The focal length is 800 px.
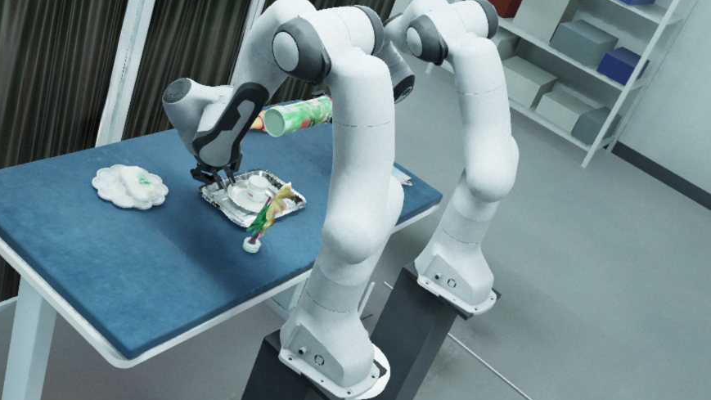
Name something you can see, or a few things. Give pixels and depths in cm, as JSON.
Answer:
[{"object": "green chip can", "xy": [297, 115], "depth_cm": 192.1}, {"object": "colorful toy", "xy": [275, 207], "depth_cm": 181.2}]

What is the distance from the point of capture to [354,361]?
5.082ft

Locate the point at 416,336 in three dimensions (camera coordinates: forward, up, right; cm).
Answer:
(203.2, -34.7, 15.6)

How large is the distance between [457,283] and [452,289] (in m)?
0.024

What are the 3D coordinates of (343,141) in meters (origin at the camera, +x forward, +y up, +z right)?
(1.377, 0.101, -0.021)

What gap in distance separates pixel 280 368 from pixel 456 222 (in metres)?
0.561

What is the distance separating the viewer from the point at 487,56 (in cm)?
171.7

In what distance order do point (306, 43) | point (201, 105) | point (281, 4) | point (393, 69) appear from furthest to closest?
point (393, 69) > point (201, 105) > point (281, 4) > point (306, 43)

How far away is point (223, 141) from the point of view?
1605mm

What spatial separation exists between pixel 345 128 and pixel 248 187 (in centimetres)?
69.9

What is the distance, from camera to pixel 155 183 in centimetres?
192.5

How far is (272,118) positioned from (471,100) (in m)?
0.479

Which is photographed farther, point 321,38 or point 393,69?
point 393,69

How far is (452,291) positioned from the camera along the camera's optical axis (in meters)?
1.947

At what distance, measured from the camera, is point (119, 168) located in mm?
1936

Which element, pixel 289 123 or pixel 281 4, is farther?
pixel 289 123

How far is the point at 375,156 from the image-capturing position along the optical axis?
4.522 ft

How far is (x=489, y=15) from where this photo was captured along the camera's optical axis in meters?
1.785
